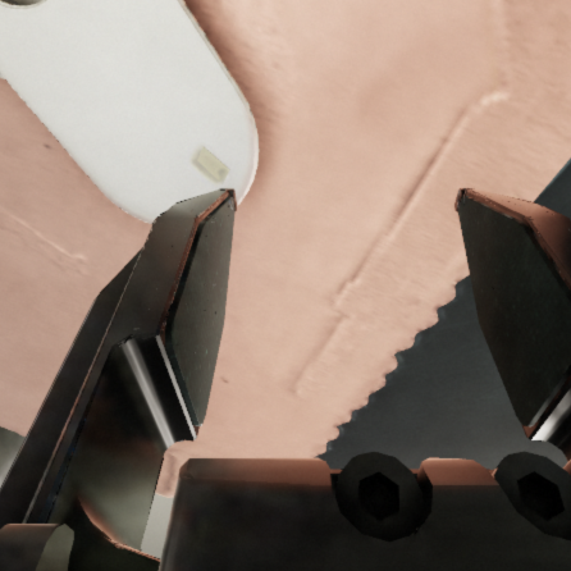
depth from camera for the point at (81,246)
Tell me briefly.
Estimated at 0.170 metres.
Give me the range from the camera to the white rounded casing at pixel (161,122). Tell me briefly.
It's roughly 0.127 metres from the lens.
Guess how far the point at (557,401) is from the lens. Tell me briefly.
The depth is 0.065 metres.
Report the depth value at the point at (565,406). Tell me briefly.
Somewhere near 0.065 metres.
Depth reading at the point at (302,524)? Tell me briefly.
0.025 metres or so.
